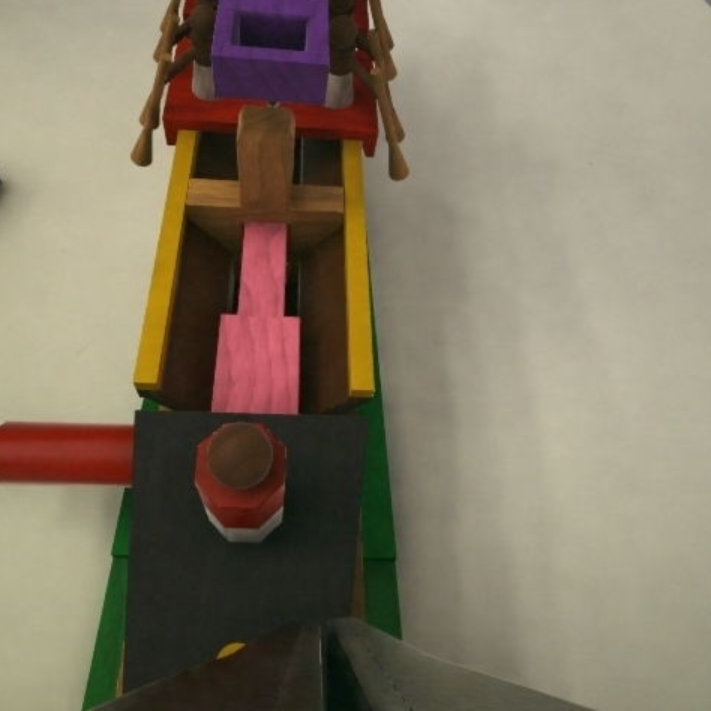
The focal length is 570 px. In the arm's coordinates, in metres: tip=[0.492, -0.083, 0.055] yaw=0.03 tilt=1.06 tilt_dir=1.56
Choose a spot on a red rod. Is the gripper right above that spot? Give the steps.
Red rod: at (6, 458)
Spot straight below the gripper: (312, 632)
Gap right in the picture: about -0.078 m
Gap up in the picture: about 0.046 m
Picture right, in the arm's axes = (cos(yaw), sin(yaw)) = (cos(0.03), sin(0.03)) = (1.000, 0.030)
Picture up, in the arm's axes = (-sin(yaw), cos(yaw)) = (-0.030, 1.000)
Move = gap right * picture right + gap up * picture up = -0.078 * (1.000, 0.030) + 0.046 * (-0.030, 1.000) = (-0.079, 0.044) m
New position = tip + move = (0.492, -0.083) + (-0.079, 0.044) = (0.413, -0.039) m
Length of the move = sqrt((-0.079)^2 + 0.044^2) = 0.090 m
Lined up (within 0.02 m)? 0.090 >= 0.02, so no
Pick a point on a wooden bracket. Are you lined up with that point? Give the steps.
Wooden bracket: at (249, 195)
Spot straight below the gripper: (312, 632)
Gap right in the picture: about -0.018 m
Gap up in the picture: about 0.105 m
Picture right, in the arm's axes = (cos(yaw), sin(yaw)) = (cos(0.03), sin(0.03)) = (1.000, 0.030)
Picture up, in the arm's axes = (-sin(yaw), cos(yaw)) = (-0.030, 1.000)
Move = gap right * picture right + gap up * picture up = -0.018 * (1.000, 0.030) + 0.105 * (-0.030, 1.000) = (-0.021, 0.104) m
New position = tip + move = (0.492, -0.083) + (-0.021, 0.104) = (0.471, 0.021) m
Length of the move = sqrt((-0.021)^2 + 0.104^2) = 0.106 m
Lined up (within 0.02 m)? 0.106 >= 0.02, so no
